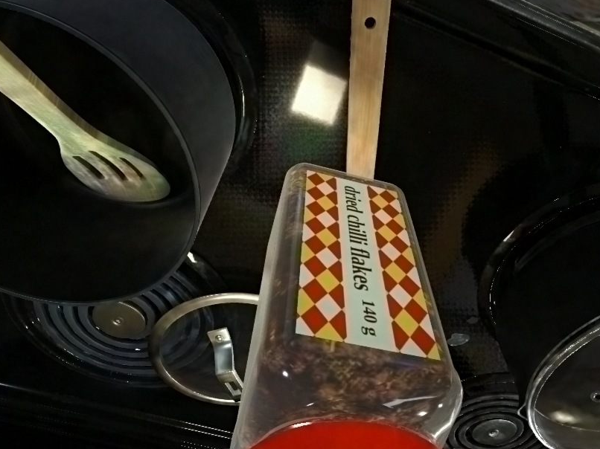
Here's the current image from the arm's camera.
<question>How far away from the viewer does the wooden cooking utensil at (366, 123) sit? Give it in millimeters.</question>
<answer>330 millimeters</answer>
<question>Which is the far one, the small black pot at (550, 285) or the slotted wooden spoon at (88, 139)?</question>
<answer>The small black pot</answer>
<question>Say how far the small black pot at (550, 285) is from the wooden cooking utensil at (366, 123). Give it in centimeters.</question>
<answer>19.0 centimeters</answer>
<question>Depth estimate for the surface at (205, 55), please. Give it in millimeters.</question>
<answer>284 millimeters</answer>
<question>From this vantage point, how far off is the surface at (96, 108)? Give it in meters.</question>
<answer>0.337 meters</answer>
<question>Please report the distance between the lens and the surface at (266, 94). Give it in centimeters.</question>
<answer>34.1 centimeters</answer>
